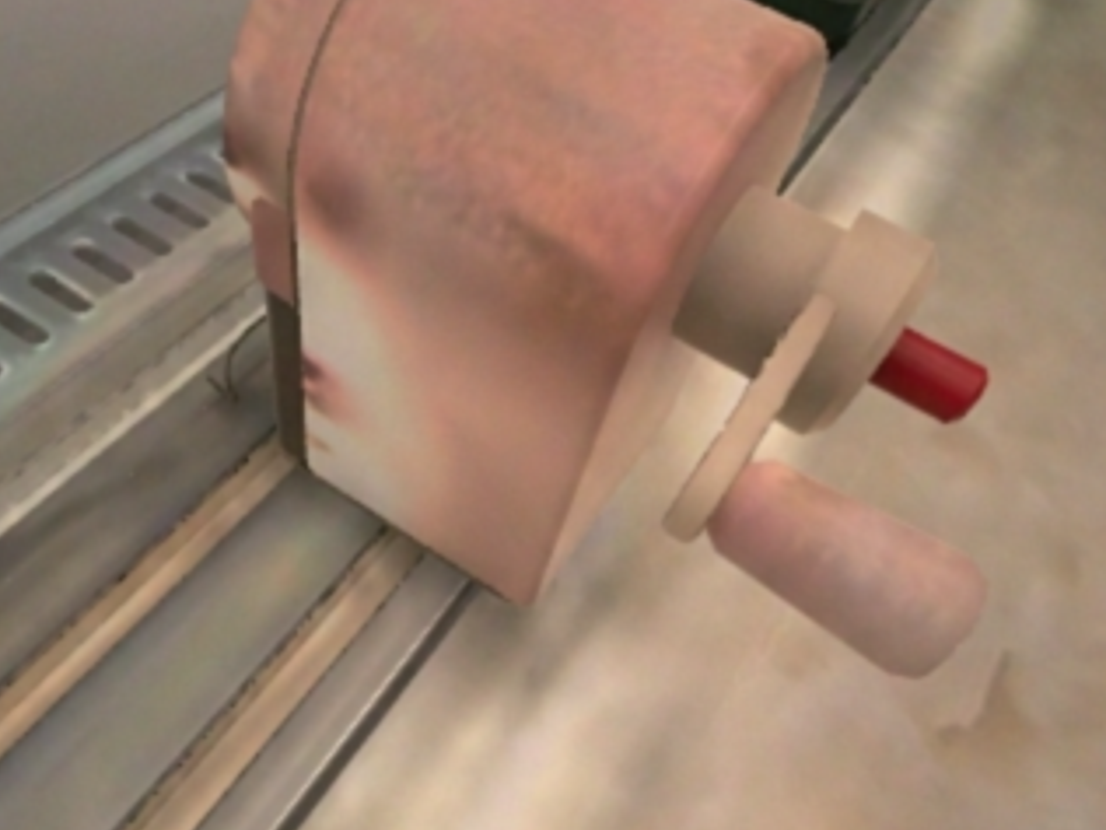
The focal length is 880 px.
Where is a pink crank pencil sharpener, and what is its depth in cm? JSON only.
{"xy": [519, 124], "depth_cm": 9.5}
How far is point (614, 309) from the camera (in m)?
0.096
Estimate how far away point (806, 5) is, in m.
0.270
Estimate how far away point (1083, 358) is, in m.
0.206
